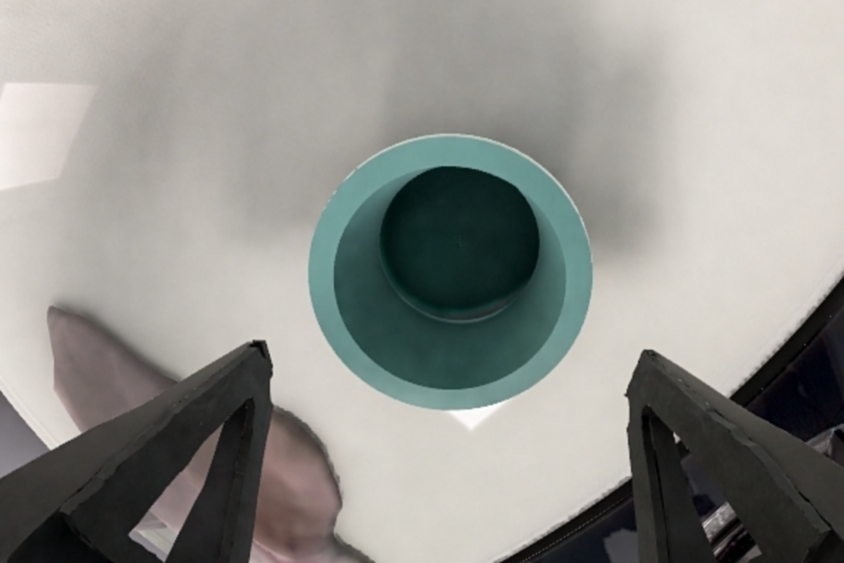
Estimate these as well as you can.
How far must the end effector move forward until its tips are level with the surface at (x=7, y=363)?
About 42 mm.

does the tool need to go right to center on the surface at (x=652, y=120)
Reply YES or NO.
YES.

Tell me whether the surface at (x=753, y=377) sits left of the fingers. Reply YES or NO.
NO.

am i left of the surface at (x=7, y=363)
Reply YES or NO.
NO.

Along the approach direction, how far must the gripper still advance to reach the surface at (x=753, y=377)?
About 37 mm.

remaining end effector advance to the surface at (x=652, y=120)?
About 71 mm.

